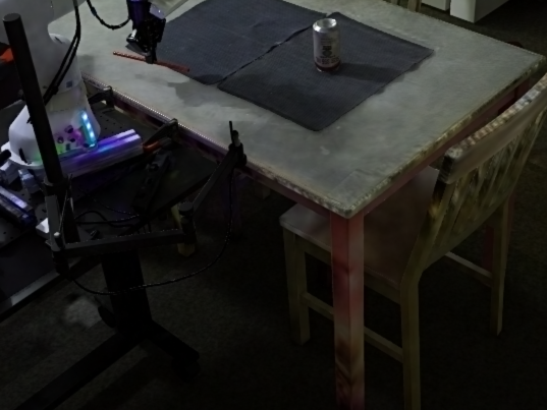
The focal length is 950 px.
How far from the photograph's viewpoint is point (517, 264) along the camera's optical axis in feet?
9.318

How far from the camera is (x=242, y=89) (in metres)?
2.288

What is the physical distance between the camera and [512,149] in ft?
6.767

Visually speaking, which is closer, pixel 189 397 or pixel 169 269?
pixel 189 397

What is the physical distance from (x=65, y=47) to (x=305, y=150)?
556 mm

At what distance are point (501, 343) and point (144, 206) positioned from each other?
1158 mm

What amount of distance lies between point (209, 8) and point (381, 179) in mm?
900

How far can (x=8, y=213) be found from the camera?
1.934m

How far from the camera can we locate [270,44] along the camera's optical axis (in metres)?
2.437

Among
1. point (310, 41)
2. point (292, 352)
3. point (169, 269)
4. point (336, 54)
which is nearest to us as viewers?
point (336, 54)

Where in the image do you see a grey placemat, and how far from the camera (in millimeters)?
(365, 66), 2329 millimeters

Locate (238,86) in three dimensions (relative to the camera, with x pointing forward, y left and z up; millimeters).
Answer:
(2297, 84, 287)

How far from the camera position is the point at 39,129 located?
1.711 m

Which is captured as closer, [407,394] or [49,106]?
[49,106]

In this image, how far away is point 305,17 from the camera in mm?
2542

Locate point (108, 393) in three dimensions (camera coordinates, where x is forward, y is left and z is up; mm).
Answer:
(2553, 449, -512)

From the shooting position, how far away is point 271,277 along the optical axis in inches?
112.78

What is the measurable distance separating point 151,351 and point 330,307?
55.0 cm

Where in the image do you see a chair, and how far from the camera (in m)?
(428, 211), 1.973 m
